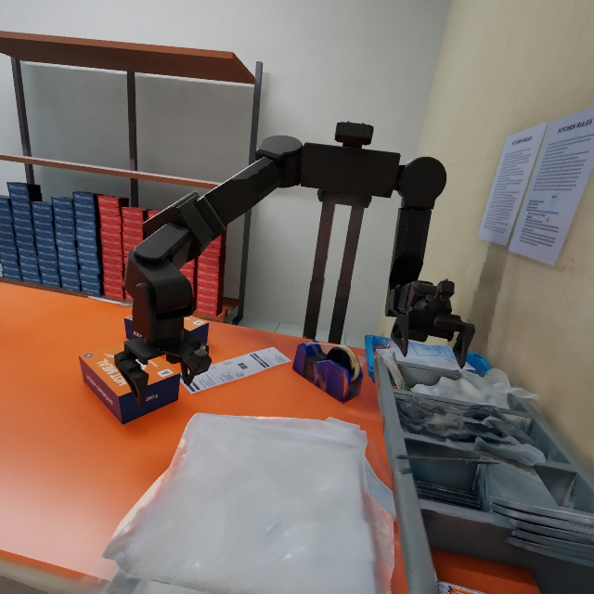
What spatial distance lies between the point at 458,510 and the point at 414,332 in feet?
1.12

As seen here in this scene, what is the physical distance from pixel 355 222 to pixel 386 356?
1.688ft

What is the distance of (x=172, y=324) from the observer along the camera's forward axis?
498 millimetres

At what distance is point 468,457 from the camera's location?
1.623 feet

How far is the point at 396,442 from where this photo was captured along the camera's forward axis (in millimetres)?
492

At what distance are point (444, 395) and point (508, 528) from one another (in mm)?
305

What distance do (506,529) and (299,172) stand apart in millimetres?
878

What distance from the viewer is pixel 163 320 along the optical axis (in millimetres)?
492

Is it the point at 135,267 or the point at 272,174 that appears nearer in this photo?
the point at 135,267

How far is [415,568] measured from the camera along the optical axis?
1.075 feet

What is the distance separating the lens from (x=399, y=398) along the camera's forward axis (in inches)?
23.87

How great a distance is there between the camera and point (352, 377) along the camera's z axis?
70.9 cm

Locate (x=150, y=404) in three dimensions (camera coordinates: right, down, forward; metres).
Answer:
(-0.265, 0.194, 0.604)

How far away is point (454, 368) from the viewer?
0.78 meters

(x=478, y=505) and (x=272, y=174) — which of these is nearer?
(x=478, y=505)

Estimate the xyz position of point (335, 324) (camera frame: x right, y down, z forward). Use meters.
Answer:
(0.137, 0.098, 1.188)

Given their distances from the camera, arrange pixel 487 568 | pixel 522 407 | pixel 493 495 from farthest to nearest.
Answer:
pixel 522 407 → pixel 493 495 → pixel 487 568
